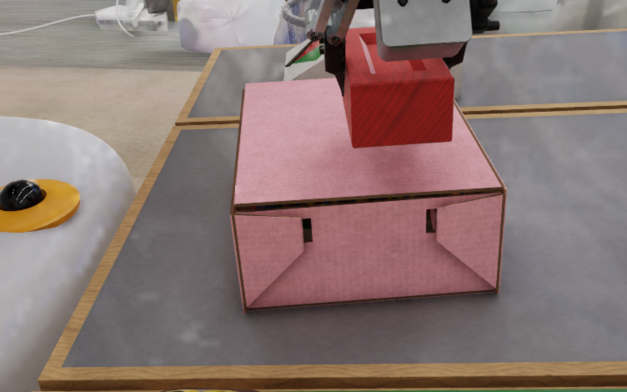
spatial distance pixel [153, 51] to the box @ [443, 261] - 60.9 in
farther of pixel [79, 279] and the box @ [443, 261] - pixel [79, 279]
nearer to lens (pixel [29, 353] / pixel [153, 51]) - pixel [29, 353]
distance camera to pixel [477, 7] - 13.7 in
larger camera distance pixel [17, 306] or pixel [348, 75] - pixel [17, 306]
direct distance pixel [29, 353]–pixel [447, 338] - 12.2 in
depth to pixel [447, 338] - 19.3 in
